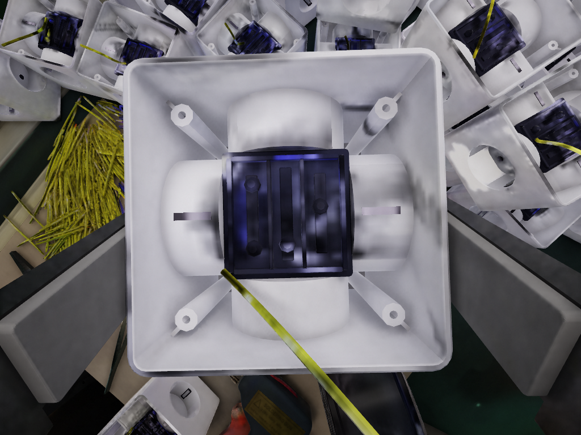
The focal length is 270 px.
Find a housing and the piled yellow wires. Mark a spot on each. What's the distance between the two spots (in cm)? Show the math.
Housing: pixel (318, 237), depth ≈ 7.9 cm
Piled yellow wires: pixel (77, 180), depth ≈ 31.2 cm
Difference across the image ≈ 26.3 cm
Depth difference = 31.2 − 7.9 = 23.3 cm
Total distance = √(difference across the image² + depth difference²) = √(26.3² + 23.3²) = 35.1 cm
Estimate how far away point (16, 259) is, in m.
0.315
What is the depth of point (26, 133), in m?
0.324
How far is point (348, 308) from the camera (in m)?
0.088
